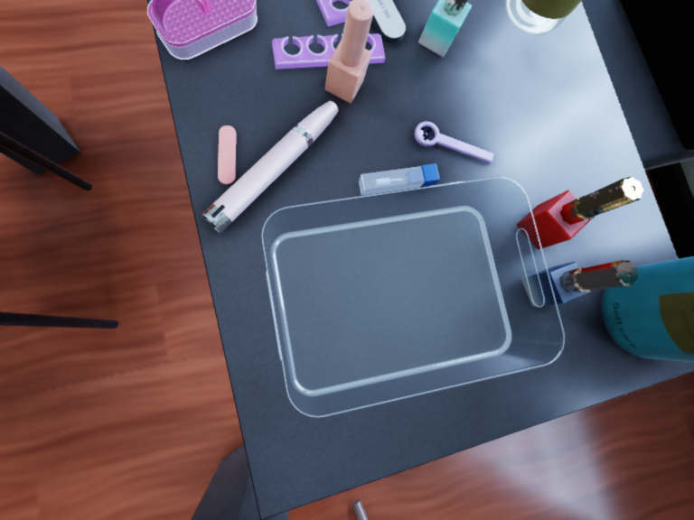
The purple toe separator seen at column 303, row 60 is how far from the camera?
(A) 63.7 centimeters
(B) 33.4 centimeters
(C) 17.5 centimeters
(B) 33.4 centimeters
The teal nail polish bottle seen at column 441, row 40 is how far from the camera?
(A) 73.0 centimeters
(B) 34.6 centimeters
(B) 34.6 centimeters
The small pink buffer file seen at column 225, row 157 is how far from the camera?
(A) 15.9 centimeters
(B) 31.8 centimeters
(B) 31.8 centimeters
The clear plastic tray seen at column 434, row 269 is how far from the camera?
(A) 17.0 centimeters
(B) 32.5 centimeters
(B) 32.5 centimeters
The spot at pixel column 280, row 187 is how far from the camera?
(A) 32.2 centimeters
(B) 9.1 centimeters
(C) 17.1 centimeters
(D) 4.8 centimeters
(A) 32.2 centimeters
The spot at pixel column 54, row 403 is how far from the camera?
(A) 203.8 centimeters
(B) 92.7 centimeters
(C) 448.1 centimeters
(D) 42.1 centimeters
(B) 92.7 centimeters
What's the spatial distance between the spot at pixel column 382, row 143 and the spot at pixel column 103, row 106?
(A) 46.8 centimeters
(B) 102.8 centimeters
(B) 102.8 centimeters
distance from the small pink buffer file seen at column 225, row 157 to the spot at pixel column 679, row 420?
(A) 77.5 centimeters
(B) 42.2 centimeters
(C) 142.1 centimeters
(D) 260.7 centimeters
(C) 142.1 centimeters
